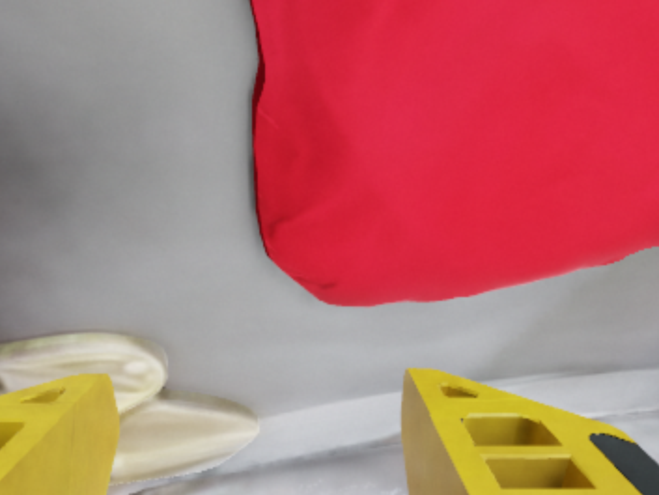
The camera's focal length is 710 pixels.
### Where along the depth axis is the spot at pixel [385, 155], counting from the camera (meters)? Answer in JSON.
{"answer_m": 0.235}

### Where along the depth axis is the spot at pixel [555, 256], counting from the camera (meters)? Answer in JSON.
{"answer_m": 0.288}

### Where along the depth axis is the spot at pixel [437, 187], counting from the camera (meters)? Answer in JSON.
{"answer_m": 0.249}

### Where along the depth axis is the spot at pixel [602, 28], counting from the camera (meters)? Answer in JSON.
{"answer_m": 0.211}

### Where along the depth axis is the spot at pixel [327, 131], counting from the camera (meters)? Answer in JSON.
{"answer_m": 0.226}

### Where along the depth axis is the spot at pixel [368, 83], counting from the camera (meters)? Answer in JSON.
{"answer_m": 0.213}

